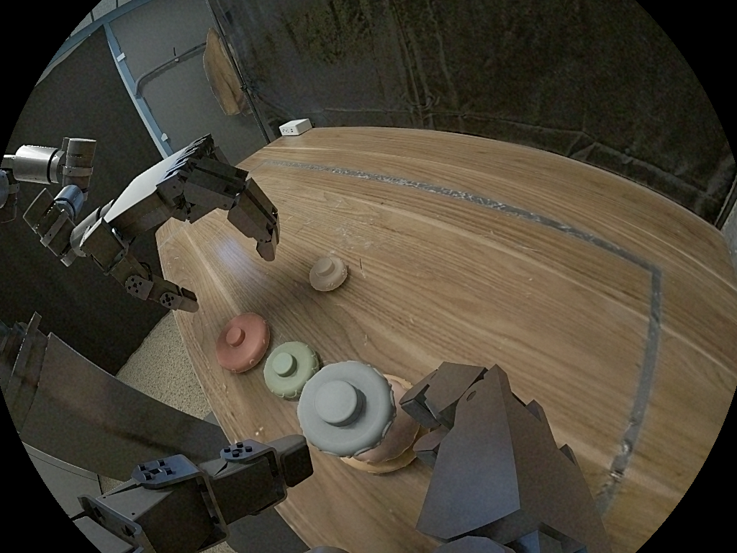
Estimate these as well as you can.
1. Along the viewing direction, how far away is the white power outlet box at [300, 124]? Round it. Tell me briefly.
I'd estimate 0.89m.
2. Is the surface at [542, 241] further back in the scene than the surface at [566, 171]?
Nope.
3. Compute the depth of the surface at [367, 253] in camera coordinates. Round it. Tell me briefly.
It's about 0.37m away.
